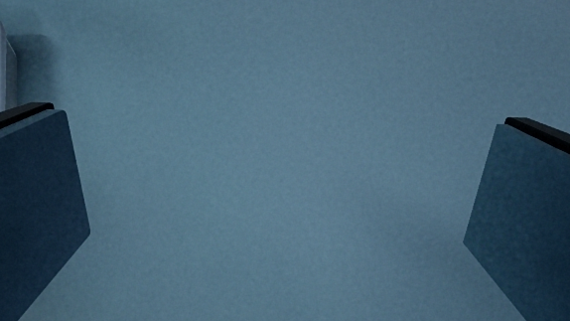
> Please estimate how far the spot at [367, 111] lies ahead of the gripper tips along its pointing axis.
a: 20 cm b: 96 cm c: 44 cm
a
> How far must the end effector move forward until its tips are level with the spot at [276, 65]?
a: 3 cm b: 12 cm c: 6 cm d: 23 cm
d
> Lateral offset, tool tip to the spot at [367, 111]?
a: 7 cm to the left b: 7 cm to the right
b
